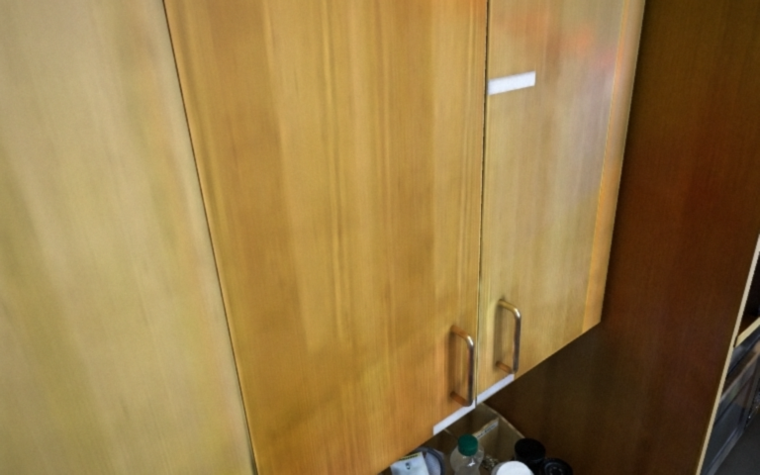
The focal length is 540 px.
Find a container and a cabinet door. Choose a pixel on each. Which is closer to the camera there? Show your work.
Container: pixel (468, 462), depth ≈ 101.7 cm
Cabinet door: pixel (550, 79), depth ≈ 60.9 cm
Compare the depths: 60.9 < 101.7
Closer to the camera: cabinet door
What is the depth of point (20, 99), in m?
0.308
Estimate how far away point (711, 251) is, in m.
0.715
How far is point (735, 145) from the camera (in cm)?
65.5
